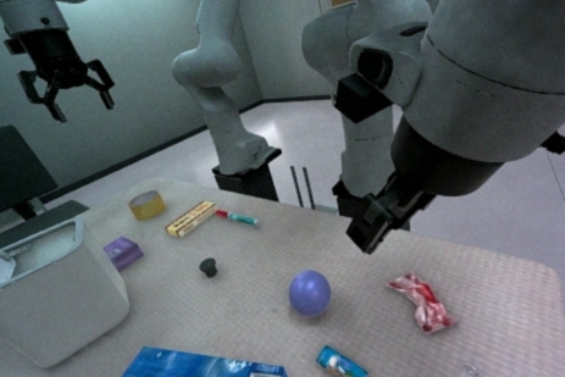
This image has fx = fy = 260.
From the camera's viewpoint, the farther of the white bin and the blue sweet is the white bin.
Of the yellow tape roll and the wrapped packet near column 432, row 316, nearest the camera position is the wrapped packet.
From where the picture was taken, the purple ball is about 0.37m away.
